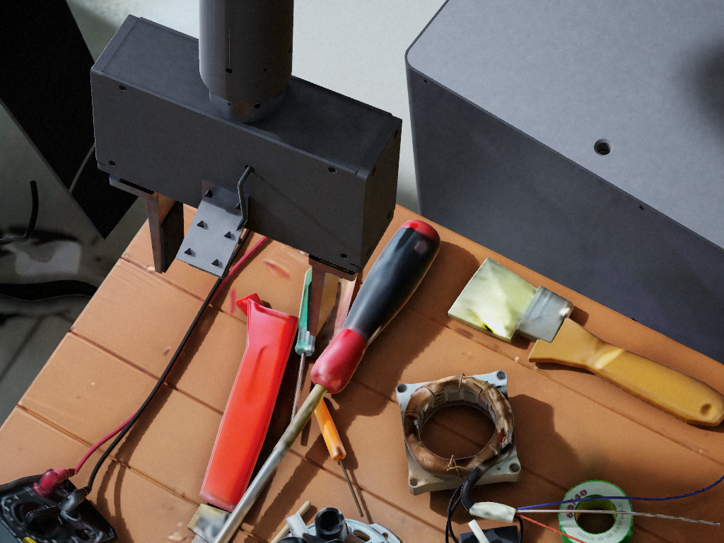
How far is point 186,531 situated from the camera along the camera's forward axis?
5.163ft

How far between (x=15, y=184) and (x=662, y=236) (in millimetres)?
608

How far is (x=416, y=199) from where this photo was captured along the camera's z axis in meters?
2.062

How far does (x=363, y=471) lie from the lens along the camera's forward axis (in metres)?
1.587

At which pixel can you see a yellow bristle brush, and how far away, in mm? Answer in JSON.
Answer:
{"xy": [522, 302], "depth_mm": 1617}

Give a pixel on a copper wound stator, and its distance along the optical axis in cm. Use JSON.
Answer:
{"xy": [425, 479], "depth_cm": 155.7}

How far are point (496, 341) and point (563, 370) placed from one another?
44 mm

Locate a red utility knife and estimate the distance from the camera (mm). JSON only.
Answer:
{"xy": [256, 411], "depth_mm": 1593}

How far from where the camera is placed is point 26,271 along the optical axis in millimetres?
2055

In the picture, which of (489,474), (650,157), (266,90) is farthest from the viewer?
(650,157)

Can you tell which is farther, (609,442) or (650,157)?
(650,157)

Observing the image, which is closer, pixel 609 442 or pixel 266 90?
pixel 266 90

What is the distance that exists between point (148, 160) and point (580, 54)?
41.5cm

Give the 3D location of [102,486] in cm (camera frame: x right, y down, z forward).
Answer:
(-15.3, 12.7, 158.7)

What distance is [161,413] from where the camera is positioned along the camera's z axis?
63.26 inches

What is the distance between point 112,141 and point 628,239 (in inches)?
17.48

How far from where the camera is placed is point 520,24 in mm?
1739

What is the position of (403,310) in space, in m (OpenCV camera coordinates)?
(0.025, 0.023, 1.630)

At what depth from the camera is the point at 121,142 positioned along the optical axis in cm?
140.7

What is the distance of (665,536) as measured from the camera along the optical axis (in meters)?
1.556
